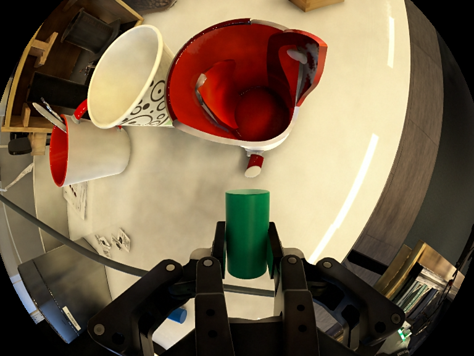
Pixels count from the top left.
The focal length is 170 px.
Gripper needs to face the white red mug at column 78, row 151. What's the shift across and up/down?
185 mm to the left; 64 mm up.
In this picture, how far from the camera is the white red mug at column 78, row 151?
132 mm.
